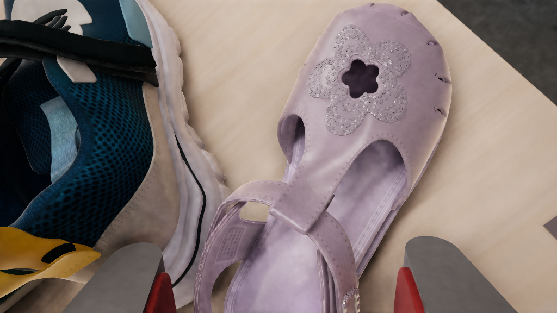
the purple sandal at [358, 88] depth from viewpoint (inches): 7.5
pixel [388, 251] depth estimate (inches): 7.4
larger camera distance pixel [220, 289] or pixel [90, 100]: pixel [220, 289]
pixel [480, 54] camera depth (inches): 7.6
